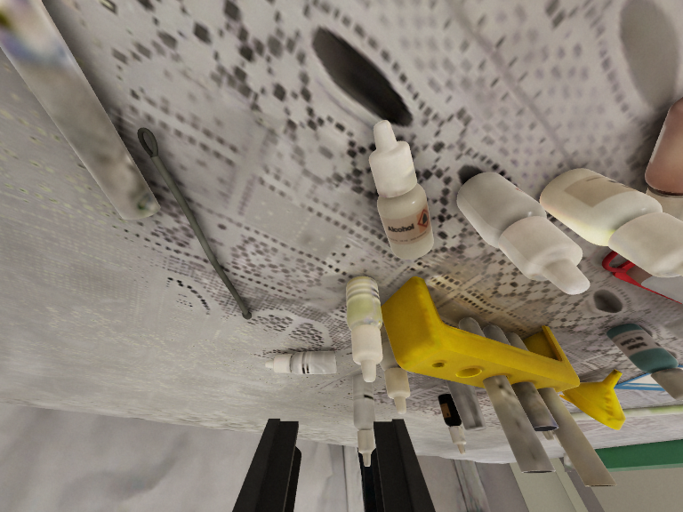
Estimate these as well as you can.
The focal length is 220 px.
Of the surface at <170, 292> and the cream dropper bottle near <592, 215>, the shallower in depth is the cream dropper bottle near <592, 215>.
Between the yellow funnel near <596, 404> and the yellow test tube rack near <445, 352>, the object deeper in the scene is the yellow funnel.
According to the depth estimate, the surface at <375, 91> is 9.0 cm from the camera.
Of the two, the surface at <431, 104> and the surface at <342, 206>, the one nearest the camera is the surface at <431, 104>.
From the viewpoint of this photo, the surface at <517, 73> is 8.6 cm away.
